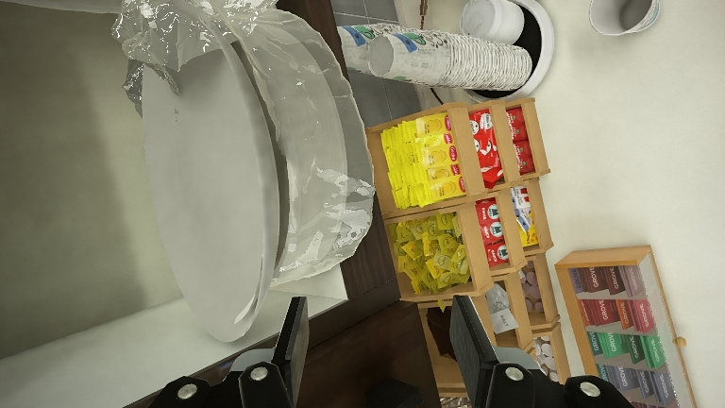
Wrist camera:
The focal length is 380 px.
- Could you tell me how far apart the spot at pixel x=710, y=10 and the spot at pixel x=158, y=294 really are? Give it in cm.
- roughly 91.0 cm
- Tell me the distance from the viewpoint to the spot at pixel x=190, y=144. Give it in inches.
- roughly 13.3 in
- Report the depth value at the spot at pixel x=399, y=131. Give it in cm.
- roughly 64.3 cm
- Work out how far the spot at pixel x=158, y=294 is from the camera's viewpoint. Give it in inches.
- roughly 19.7 in
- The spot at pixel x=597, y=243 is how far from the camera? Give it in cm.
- roughly 76.6 cm
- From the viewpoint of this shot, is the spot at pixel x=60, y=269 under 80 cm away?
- yes
